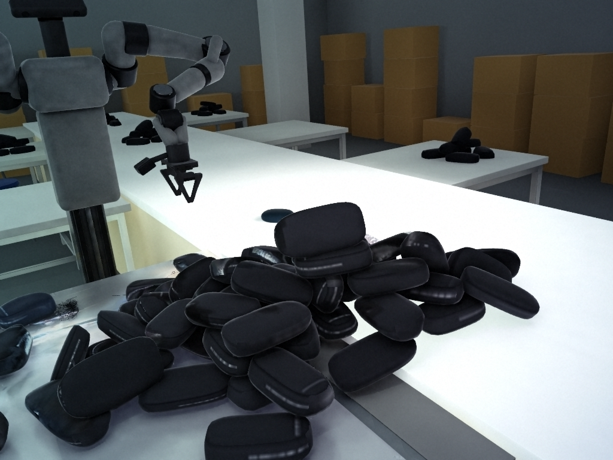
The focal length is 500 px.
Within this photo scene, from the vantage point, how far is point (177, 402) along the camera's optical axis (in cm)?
73.3

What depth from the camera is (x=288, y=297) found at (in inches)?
32.96

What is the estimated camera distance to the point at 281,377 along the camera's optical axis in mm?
697

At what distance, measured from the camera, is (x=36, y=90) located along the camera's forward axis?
126.3 cm

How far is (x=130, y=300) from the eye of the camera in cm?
104.0

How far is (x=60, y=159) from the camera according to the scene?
136.1 centimetres

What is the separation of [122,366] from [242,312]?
0.192m

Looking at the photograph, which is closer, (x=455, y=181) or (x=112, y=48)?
(x=112, y=48)

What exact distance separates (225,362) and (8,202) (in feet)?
5.443

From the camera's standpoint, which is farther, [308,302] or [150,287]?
[150,287]

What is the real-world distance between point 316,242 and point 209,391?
11.70 inches

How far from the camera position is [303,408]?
663 mm

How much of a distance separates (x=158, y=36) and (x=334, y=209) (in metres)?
0.830

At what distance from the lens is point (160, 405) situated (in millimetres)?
731

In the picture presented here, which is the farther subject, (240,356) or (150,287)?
(150,287)

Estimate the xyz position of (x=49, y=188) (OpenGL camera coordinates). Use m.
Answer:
(-1.120, 0.179, -2.158)

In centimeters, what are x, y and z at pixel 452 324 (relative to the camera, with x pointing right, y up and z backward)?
(25.6, -16.5, -86.5)

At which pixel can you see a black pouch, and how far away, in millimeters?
(121,383), 722 millimeters
